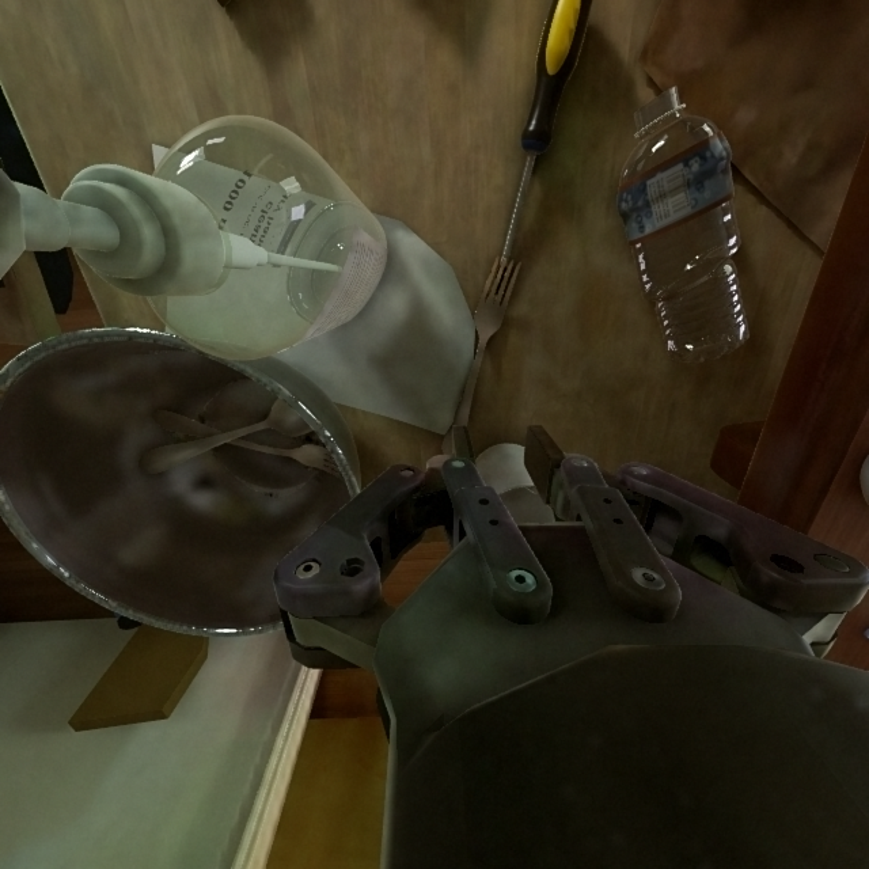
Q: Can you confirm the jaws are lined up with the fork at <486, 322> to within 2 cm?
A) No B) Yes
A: A
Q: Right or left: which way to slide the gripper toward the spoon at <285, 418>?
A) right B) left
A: B
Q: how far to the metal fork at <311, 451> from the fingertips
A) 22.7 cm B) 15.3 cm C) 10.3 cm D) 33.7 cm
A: A
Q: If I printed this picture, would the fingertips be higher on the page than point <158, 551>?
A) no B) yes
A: B
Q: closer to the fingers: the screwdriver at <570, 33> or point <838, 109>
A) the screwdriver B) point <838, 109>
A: A
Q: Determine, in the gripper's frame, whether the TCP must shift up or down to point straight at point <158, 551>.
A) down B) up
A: A
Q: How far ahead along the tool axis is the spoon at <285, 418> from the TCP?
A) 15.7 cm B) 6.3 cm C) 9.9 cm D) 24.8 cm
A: A
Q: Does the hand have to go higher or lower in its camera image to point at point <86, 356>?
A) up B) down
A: A
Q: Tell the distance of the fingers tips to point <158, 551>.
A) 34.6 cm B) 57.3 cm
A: A
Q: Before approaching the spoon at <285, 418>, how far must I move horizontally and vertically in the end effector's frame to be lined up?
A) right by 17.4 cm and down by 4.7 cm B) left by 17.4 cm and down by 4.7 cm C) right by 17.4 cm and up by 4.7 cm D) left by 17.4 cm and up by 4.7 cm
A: B
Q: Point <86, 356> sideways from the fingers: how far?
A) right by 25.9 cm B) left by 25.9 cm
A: B
